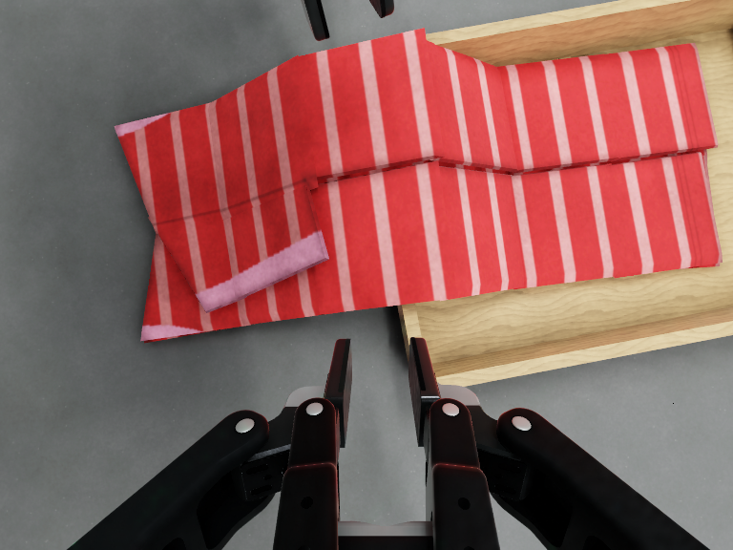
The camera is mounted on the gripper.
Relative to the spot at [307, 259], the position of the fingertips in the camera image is lower.
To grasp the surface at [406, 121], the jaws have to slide right.
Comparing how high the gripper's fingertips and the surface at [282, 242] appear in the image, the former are lower.
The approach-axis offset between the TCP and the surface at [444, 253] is 5.1cm.
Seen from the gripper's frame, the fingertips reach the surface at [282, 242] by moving 5.8cm to the left, 3.2cm up and 7.2cm forward.
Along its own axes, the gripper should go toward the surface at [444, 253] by 3.5cm to the right and 3.1cm up.
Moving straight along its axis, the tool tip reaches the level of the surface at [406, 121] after 8.4cm.
